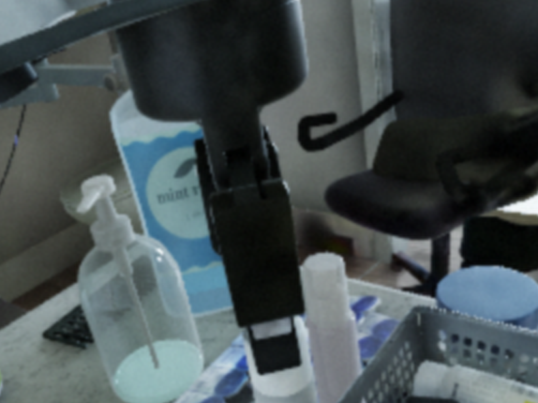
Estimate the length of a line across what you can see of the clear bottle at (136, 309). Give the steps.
Actual size ~ 17.5 cm
Opposite edges: (93, 177), (167, 400)
Size in pixels = sqrt((167 - 93)**2 + (400 - 177)**2) = 235 px
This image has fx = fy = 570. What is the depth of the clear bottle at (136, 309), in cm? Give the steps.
Distance from the camera = focal length * actual size / size in pixels = 570 * 17.5 / 235 = 42.4 cm
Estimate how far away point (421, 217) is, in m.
1.48
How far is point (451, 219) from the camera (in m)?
1.48
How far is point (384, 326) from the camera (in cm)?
46.0
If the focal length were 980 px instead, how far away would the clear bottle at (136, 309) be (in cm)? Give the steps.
Distance from the camera = focal length * actual size / size in pixels = 980 * 17.5 / 235 = 73.0 cm
